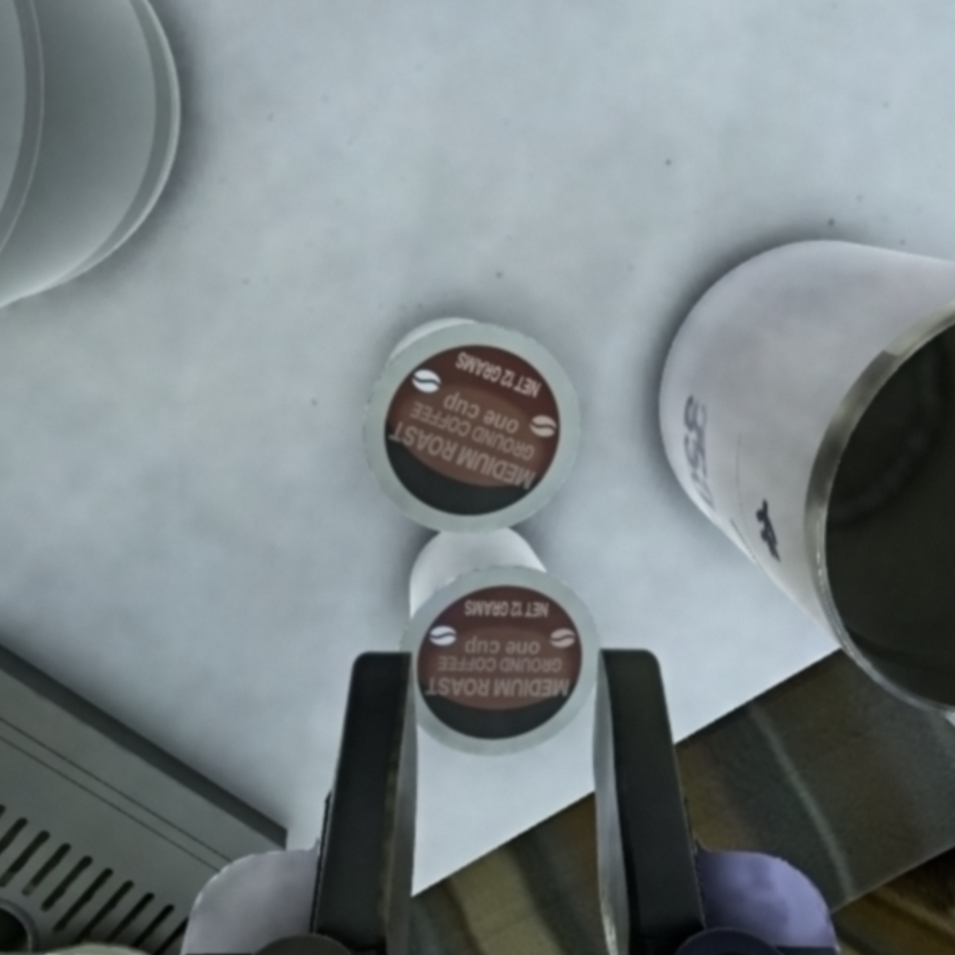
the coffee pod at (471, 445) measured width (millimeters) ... 49
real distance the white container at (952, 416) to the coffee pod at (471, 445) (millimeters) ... 146
